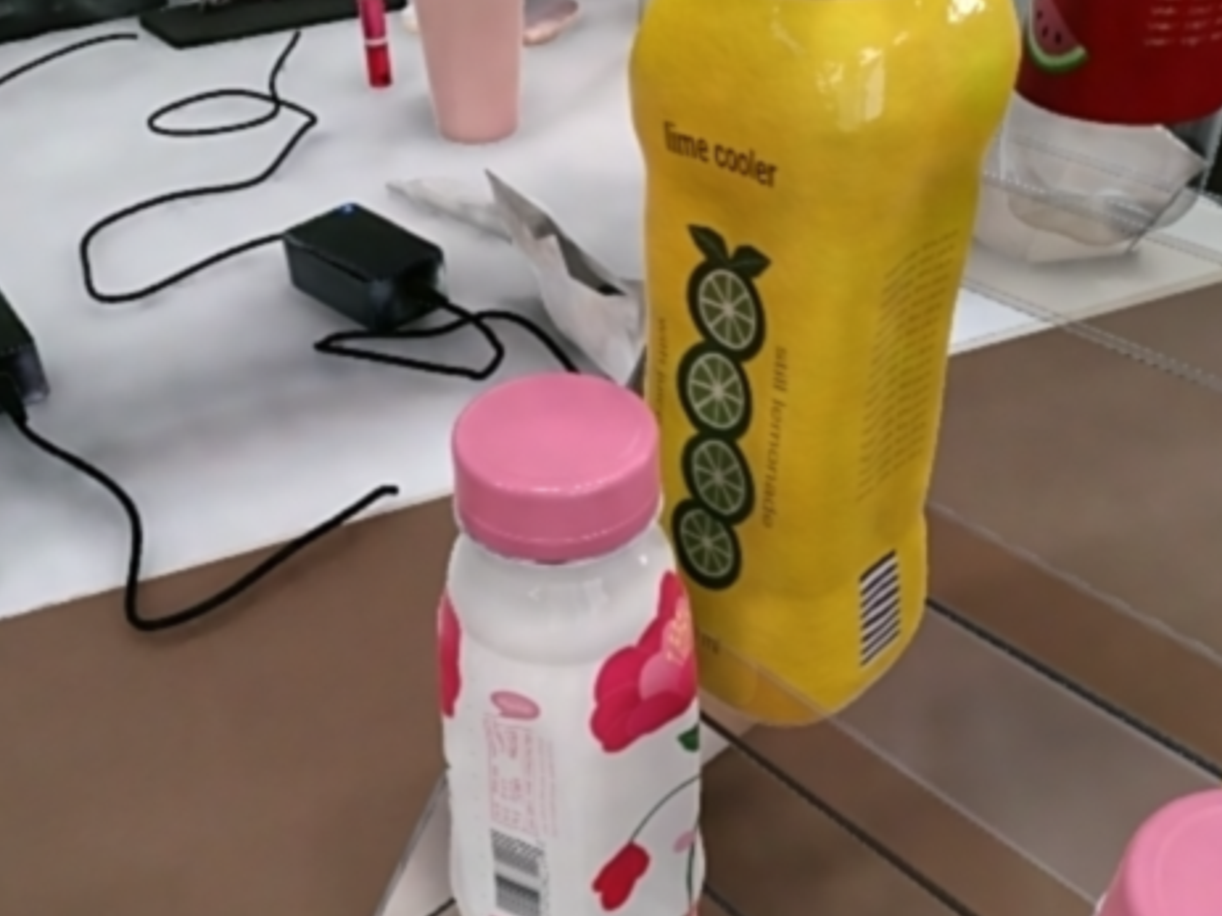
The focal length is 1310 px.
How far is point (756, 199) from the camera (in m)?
0.24
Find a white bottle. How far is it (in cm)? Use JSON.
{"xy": [584, 830], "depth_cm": 27.4}
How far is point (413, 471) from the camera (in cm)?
58.5
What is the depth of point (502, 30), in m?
0.81
